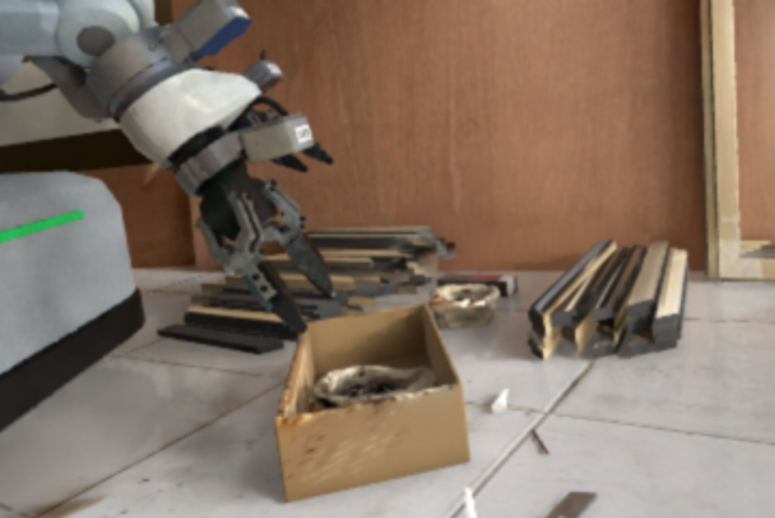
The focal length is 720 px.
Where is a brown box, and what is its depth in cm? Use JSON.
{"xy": [426, 433], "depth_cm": 55.1}
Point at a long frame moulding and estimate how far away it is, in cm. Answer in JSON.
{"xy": [673, 293], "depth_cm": 79.8}
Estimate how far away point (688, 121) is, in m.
1.039
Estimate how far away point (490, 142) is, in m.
1.185
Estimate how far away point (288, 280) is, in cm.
106.1
